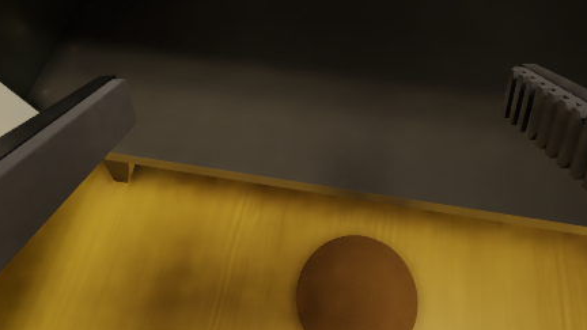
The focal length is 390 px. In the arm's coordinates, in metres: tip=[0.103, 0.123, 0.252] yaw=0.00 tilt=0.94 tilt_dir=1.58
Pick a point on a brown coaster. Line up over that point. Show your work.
Brown coaster: pixel (358, 296)
Spot straight below the gripper: (321, 266)
Offset right in the picture ~ 0.027 m
Offset up in the picture ~ -0.024 m
Picture right, in the arm's axes = (cos(yaw), sin(yaw)) = (cos(0.00), sin(0.00)) = (1.000, 0.000)
Picture up, in the arm's axes = (-sin(yaw), cos(yaw)) = (0.000, 1.000)
Move = offset right * picture right + offset up * picture up = 0.027 * (1.000, 0.000) + (-0.024) * (0.000, 1.000) = (0.027, -0.024) m
Target = tip + move = (0.103, 0.123) + (0.027, -0.024) = (0.130, 0.099) m
Length of the move = sqrt(0.027**2 + (-0.024)**2) = 0.036 m
Lined up before moving (within 0.02 m)? 0.036 >= 0.02, so no
